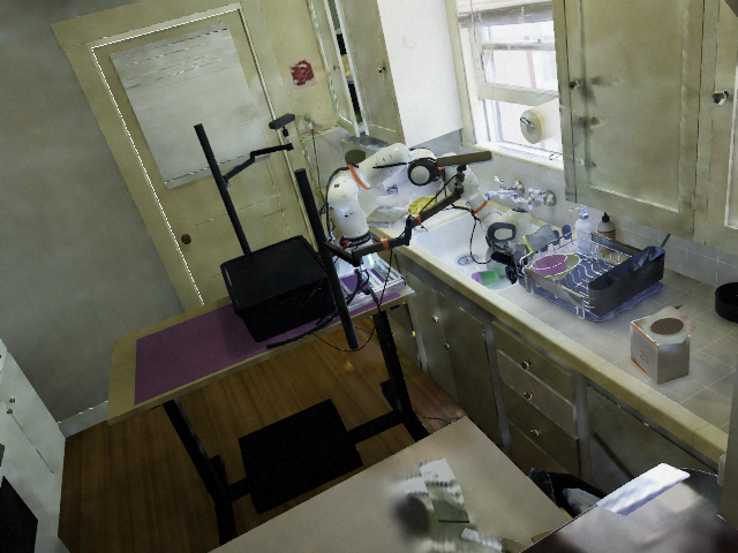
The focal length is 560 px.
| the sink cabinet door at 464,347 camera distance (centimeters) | 241 |
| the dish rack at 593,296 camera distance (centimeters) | 173 |
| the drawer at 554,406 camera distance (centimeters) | 189 |
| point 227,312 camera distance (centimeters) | 242 |
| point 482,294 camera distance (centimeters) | 207 |
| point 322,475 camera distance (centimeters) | 247 |
